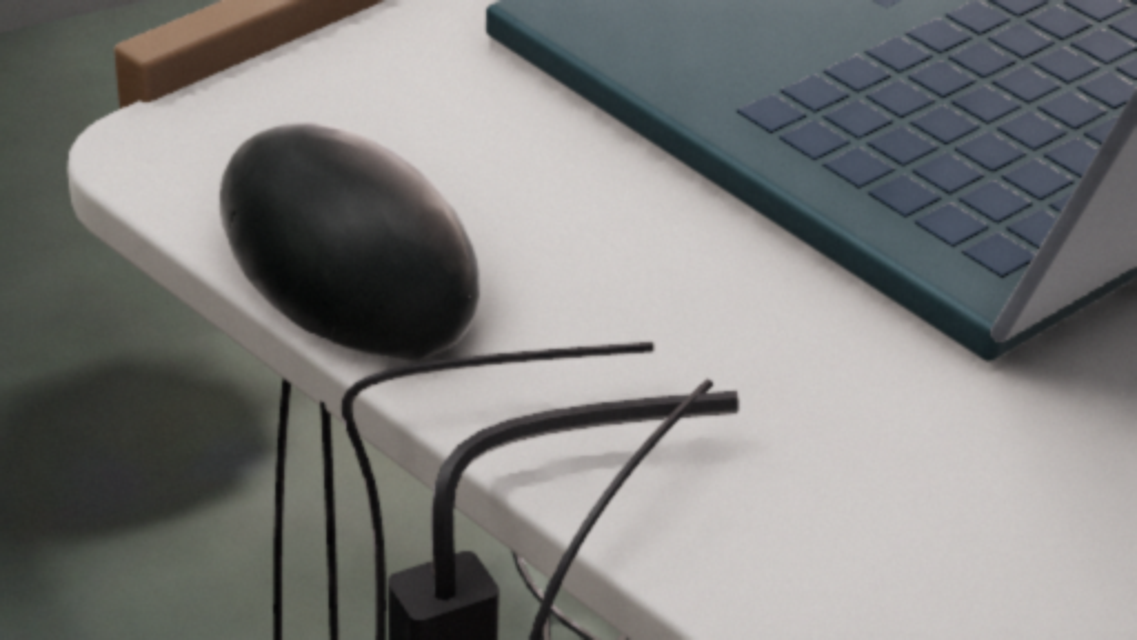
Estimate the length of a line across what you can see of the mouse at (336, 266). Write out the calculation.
Real size ≈ 5.6 cm
Edge pixels: (305, 330), (395, 152)
Size in pixels = sqrt((395 - 305)^2 + (330 - 152)^2) = 199 px
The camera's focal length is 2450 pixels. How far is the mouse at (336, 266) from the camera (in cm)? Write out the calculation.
Depth = focal length * real size / size in pixels = 2450 * 5.6 / 199 = 68.9 cm
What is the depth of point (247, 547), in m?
1.55
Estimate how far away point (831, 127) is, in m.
0.72
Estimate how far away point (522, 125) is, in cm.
74.0
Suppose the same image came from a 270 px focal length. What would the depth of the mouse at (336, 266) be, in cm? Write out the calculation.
Depth = focal length * real size / size in pixels = 270 * 5.6 / 199 = 7.6 cm
